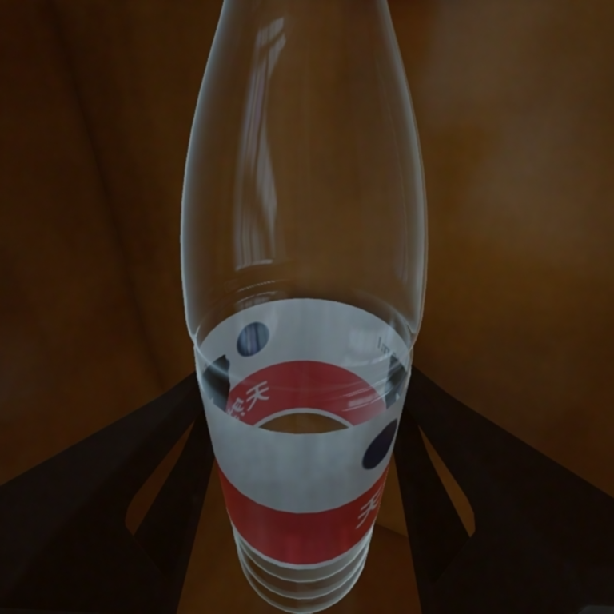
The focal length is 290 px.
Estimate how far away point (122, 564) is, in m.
0.056
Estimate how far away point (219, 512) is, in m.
0.182
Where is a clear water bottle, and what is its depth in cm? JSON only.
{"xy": [293, 285], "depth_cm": 4.9}
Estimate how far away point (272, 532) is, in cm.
8.6
